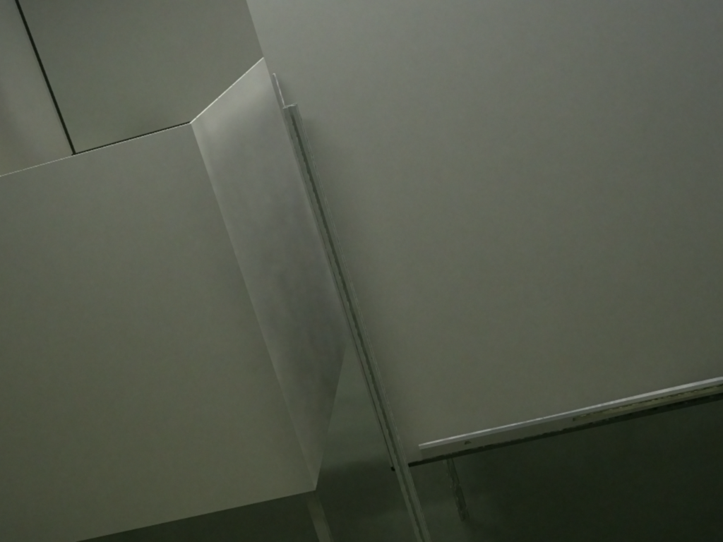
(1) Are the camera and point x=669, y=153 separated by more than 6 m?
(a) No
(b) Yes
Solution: a
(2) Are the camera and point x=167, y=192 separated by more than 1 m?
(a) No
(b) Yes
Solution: b
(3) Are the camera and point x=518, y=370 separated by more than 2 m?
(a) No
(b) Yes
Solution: b
